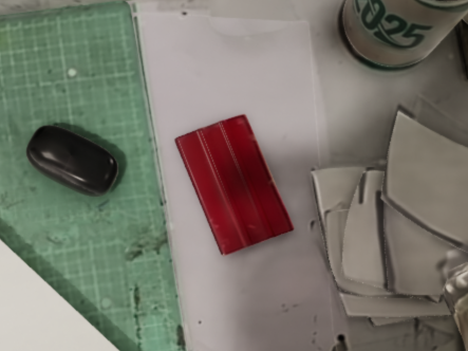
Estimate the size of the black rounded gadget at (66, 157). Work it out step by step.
Actual span ≈ 7.2 cm
Edges: (29, 139), (114, 181)
Span in pixels = sqrt((114 - 29)^2 + (181 - 139)^2) = 95 px
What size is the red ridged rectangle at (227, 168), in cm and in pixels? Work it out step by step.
Actual span ≈ 10.3 cm
Edges: (210, 124), (258, 242)
Span in pixels = sqrt((258 - 210)^2 + (242 - 124)^2) = 127 px
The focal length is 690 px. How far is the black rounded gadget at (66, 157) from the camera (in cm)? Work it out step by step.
Distance = focal length * actual span / span in pixels = 690 * 7.2 / 95 = 52.3 cm
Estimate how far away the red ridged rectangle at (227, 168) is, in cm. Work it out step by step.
Distance = focal length * actual span / span in pixels = 690 * 10.3 / 127 = 56.0 cm
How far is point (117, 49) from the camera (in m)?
0.564
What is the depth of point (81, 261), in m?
0.534
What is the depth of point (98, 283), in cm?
53.1
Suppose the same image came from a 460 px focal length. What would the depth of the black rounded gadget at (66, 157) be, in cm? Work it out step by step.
Distance = focal length * actual span / span in pixels = 460 * 7.2 / 95 = 34.9 cm
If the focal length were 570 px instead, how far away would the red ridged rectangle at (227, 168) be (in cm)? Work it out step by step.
Distance = focal length * actual span / span in pixels = 570 * 10.3 / 127 = 46.2 cm
